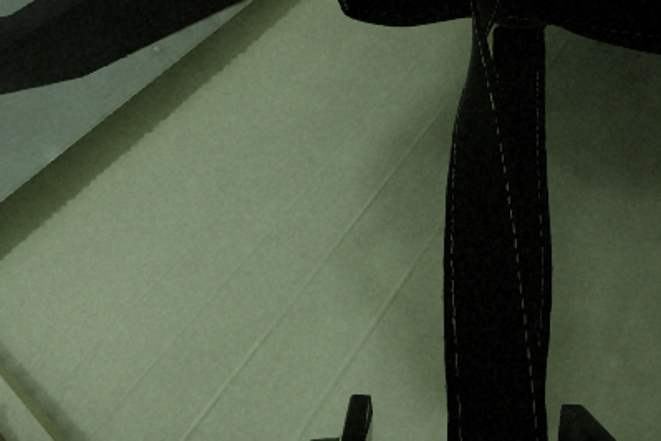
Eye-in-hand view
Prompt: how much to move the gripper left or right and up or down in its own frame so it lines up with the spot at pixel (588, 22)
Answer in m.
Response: Right by 0.090 metres, then up by 0.181 metres.

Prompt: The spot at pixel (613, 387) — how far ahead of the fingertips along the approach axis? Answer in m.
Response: 0.111 metres.

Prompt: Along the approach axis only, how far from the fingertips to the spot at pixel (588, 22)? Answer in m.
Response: 0.135 metres.

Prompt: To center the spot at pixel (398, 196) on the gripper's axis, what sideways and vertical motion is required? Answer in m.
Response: Left by 0.016 metres, then up by 0.083 metres.

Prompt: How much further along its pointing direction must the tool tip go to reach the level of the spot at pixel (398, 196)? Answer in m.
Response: 0.290 metres.

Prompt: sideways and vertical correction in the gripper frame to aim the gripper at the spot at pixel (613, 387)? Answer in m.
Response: Right by 0.109 metres, then down by 0.033 metres.

